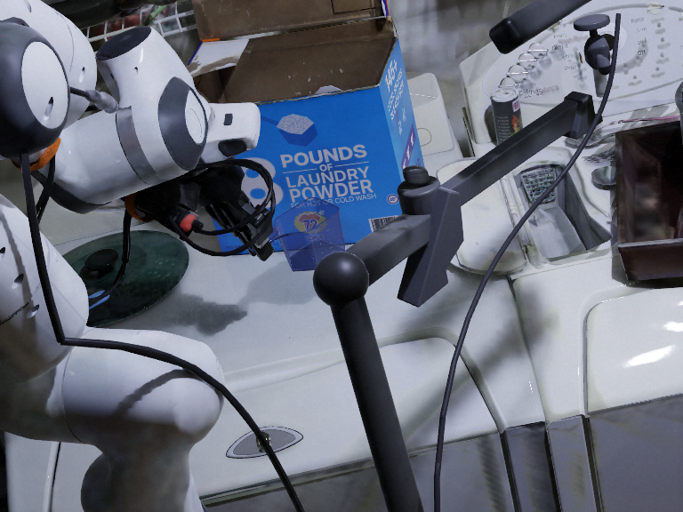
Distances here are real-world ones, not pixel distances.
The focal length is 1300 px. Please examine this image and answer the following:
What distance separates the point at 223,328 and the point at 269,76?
39.4 cm

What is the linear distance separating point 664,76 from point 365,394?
3.560ft

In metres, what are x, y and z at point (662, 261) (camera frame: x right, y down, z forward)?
(0.396, 0.007, 1.601)

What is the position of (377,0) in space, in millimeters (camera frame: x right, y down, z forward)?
(50, -354, 1801)

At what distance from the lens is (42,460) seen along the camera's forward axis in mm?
1655

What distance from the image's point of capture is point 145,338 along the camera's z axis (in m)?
1.184

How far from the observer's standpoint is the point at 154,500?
4.074ft

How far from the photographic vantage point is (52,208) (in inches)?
80.41

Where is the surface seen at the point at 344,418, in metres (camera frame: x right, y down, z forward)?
(0.004, 0.202, 1.618)

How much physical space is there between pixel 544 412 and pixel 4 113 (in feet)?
2.799

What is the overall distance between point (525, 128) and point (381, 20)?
0.578 m

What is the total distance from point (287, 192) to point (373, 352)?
0.753 meters

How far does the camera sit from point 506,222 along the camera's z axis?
1.787m

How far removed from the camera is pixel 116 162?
1.373 m

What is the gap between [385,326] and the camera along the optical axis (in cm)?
167.3

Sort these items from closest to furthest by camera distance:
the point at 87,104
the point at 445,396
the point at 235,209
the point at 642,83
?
the point at 445,396 → the point at 87,104 → the point at 235,209 → the point at 642,83

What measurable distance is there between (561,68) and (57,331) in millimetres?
1141

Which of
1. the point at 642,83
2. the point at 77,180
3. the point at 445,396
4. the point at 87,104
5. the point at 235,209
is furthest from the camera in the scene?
the point at 642,83

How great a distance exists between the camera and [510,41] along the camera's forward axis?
1246 mm

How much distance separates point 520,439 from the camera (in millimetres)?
1604

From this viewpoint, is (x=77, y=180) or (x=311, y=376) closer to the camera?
(x=77, y=180)

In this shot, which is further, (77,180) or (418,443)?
(418,443)

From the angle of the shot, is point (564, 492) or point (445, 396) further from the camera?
point (564, 492)
